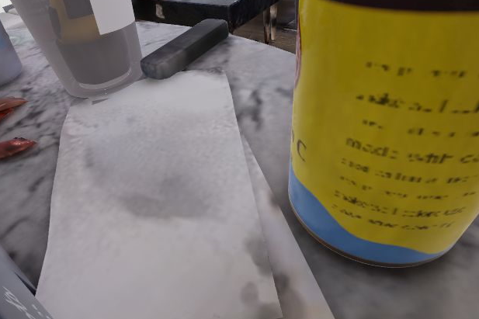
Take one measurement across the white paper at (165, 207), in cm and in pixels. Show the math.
Real span ≈ 12.0 cm
Edges: (49, 232), (252, 190)
Span in the image = √((252 − 49)² + (232 − 190)²) = 207 px
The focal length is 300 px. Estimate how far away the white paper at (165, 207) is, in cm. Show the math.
Depth = focal length × real span ÷ span in the image = 300 × 12.0 ÷ 207 = 17.4 cm
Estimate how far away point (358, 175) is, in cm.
10.5
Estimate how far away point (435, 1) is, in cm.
6.4
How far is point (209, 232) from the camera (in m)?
0.16
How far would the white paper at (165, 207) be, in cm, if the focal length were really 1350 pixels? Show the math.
Depth = focal length × real span ÷ span in the image = 1350 × 12.0 ÷ 207 = 78.3 cm
